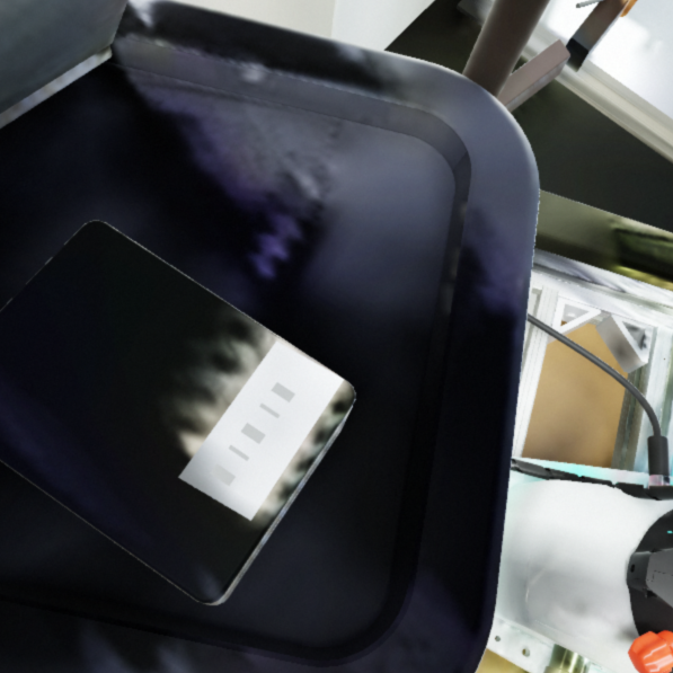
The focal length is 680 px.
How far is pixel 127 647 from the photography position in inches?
11.33

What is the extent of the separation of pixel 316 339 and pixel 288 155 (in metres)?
0.123

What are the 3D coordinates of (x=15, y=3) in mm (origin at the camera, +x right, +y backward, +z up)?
(-111, -238, 115)

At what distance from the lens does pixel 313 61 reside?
421 mm

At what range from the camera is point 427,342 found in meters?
0.381

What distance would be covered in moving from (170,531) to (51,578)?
0.269 ft

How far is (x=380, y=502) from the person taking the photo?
1.131 feet

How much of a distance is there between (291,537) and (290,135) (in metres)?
0.241

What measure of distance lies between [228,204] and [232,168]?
2.5cm

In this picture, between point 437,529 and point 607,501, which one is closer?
point 437,529

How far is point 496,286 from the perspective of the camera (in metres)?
0.375

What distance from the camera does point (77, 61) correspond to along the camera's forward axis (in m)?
0.377

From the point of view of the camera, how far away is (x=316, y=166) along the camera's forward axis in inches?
16.46

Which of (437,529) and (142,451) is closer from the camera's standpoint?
(142,451)

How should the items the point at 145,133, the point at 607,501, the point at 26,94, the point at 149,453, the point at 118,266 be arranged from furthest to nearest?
the point at 607,501 → the point at 145,133 → the point at 26,94 → the point at 118,266 → the point at 149,453

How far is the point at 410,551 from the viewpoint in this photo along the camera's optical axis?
320 mm

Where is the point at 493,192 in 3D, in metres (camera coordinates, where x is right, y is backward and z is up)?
(0.092, -0.399, 0.084)

